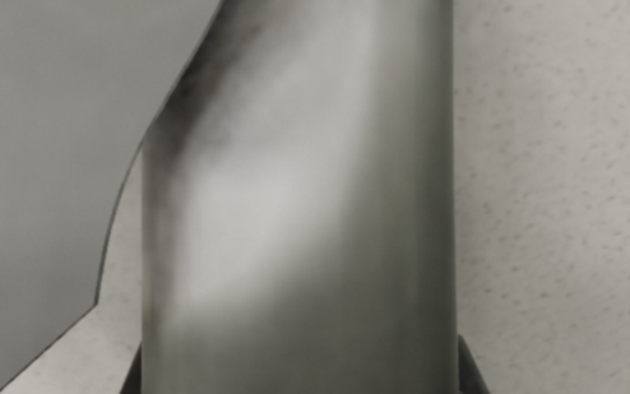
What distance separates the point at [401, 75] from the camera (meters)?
0.135 m
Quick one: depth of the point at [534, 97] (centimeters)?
22.8 cm
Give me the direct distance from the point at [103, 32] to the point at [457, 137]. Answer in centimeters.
14.5 cm
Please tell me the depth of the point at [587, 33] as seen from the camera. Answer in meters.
0.222 m
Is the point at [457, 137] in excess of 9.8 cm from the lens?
yes
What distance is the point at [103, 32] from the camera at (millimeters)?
113 mm
